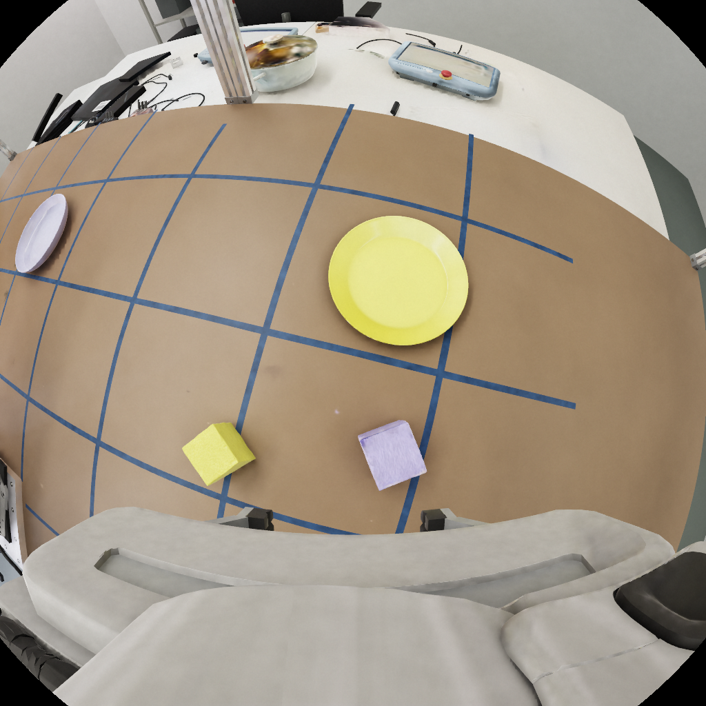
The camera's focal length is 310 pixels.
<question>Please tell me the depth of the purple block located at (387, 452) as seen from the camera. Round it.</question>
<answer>0.32 metres</answer>
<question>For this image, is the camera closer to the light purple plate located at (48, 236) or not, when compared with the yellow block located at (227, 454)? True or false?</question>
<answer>False</answer>
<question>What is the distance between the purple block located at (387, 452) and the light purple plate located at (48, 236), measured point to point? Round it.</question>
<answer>0.84 metres</answer>
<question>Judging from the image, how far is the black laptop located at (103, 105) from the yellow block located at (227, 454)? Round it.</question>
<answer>1.27 metres</answer>
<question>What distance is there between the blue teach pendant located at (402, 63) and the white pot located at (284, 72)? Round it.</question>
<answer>0.31 metres</answer>
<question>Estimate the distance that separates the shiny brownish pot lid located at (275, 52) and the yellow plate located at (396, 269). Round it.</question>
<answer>0.65 metres</answer>
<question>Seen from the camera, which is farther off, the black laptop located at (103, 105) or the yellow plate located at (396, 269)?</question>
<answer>The black laptop</answer>
